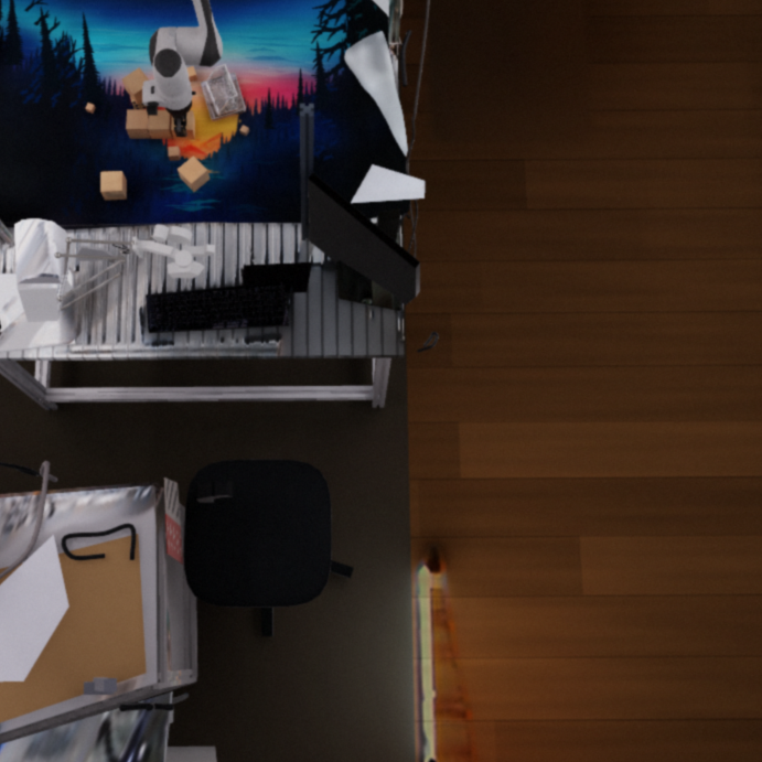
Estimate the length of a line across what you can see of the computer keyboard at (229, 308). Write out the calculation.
True span ≈ 37.3 cm
Endpoints: (147, 316), (285, 303)
Apparent span = √((285 − 147)² + (316 − 303)²) = 139 px
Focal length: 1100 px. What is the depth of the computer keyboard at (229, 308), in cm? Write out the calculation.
Distance = focal length × true span / apparent span = 1100 × 37.3 / 139 = 295.2 cm
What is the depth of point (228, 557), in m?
3.105
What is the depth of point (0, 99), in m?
3.168
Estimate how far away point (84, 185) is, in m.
3.099
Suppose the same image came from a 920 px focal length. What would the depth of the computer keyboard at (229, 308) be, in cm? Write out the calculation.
Distance = focal length × true span / apparent span = 920 × 37.3 / 139 = 246.9 cm
